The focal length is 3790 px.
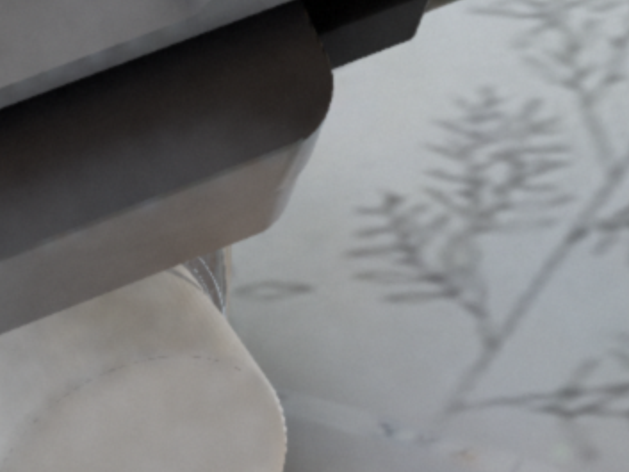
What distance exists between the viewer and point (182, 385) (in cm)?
37.7

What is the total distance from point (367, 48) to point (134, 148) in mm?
30

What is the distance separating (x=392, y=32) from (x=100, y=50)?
0.117ft

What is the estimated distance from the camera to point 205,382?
0.378 m

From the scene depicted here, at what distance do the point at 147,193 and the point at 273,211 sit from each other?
0.022 m

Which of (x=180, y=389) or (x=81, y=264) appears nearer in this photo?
(x=81, y=264)

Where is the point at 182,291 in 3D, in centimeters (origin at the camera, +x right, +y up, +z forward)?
(-1.4, -0.6, 38.8)

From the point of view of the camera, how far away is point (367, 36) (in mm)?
328

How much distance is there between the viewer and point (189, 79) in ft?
1.026

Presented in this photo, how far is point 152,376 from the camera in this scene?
1.230ft

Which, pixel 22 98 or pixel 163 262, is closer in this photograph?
pixel 22 98

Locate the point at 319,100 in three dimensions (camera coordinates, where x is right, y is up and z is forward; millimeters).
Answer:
(0, 11, 314)

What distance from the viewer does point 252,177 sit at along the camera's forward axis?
1.031 feet

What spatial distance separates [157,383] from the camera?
376 millimetres

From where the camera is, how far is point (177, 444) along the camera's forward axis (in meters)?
0.382

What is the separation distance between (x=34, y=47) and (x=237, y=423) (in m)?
0.089

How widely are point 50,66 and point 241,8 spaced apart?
17 mm

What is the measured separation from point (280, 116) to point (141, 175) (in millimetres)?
13

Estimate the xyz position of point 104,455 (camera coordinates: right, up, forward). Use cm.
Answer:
(-2.1, -2.2, 37.8)

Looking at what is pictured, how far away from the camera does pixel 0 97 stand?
0.997 feet

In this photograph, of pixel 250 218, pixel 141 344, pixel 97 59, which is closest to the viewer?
pixel 97 59

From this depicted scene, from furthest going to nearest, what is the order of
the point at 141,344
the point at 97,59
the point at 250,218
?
the point at 141,344 > the point at 250,218 > the point at 97,59
